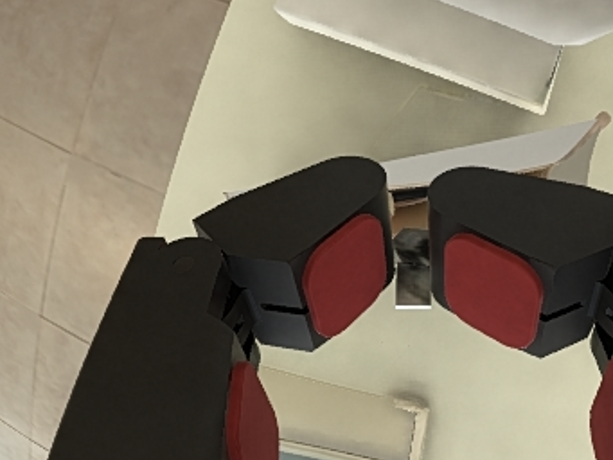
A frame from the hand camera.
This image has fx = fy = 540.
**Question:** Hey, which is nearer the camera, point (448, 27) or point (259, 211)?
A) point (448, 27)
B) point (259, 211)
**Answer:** B)

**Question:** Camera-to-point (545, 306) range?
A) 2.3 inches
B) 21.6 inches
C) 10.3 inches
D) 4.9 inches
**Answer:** D)

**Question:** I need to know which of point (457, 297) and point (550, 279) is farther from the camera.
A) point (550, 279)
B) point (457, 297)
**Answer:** B)

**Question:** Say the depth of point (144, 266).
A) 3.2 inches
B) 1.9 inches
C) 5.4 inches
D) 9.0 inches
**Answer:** C)

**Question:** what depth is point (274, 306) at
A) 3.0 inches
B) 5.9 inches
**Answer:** B)

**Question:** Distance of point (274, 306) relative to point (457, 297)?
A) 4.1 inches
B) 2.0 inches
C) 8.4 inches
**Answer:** B)

